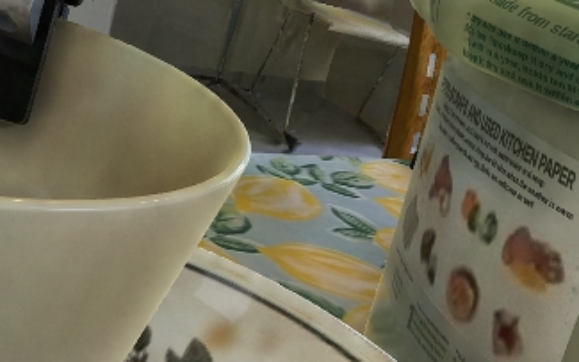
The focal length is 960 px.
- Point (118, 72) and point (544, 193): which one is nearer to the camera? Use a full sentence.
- Depth-wise, of point (118, 72) and point (544, 193), the nearer is point (118, 72).
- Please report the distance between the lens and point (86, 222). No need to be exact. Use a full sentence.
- Point (86, 222) sits 17 cm from the camera.
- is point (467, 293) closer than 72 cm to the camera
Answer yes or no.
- yes
